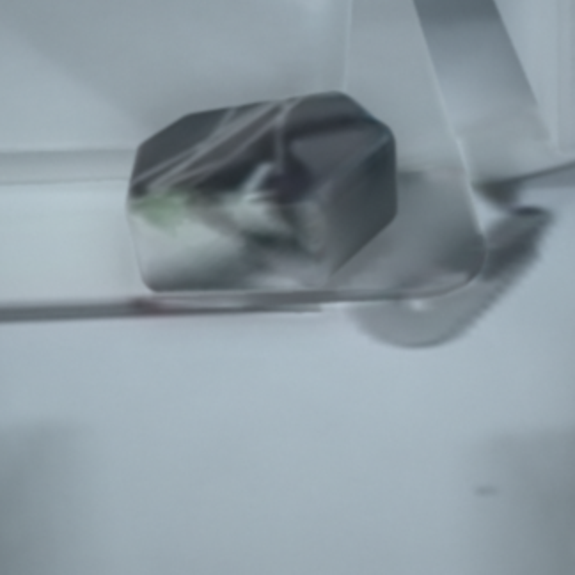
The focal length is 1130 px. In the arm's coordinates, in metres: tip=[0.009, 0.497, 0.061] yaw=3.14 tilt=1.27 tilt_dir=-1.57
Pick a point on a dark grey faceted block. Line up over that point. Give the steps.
Dark grey faceted block: pixel (252, 213)
Spot straight below the gripper: (267, 476)
Error right in the image: about -0.002 m
Error up in the image: about 0.033 m
Image right, in the arm's axes = (cos(yaw), sin(yaw)) = (cos(3.14), sin(3.14)) = (-1.000, 0.002)
Image up, in the arm's axes = (-sin(yaw), cos(yaw)) = (-0.002, -1.000)
Move = error right * image right + error up * image up = -0.002 * (-1.000, 0.002) + 0.033 * (-0.002, -1.000) = (0.002, -0.033) m
Target = tip + move = (0.009, 0.497) + (0.002, -0.033) = (0.011, 0.464) m
Length of the move = sqrt(0.002^2 + (-0.033)^2) = 0.033 m
Already lined up (within 0.02 m)? 0.033 >= 0.02, so no
